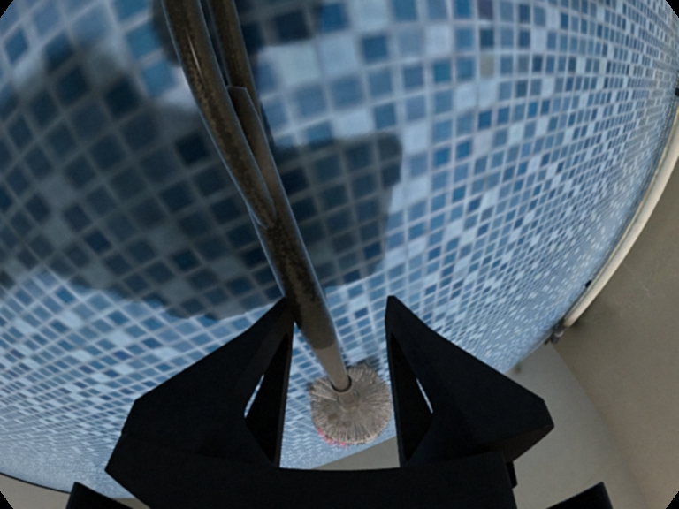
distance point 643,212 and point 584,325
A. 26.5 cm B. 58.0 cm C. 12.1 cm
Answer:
B
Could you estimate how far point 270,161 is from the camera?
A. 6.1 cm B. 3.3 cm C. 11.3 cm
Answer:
A
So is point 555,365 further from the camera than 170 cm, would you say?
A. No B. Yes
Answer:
A
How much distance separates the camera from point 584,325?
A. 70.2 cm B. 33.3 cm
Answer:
A
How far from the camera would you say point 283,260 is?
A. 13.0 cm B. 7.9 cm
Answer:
B
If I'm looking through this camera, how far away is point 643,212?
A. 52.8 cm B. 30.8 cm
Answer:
B
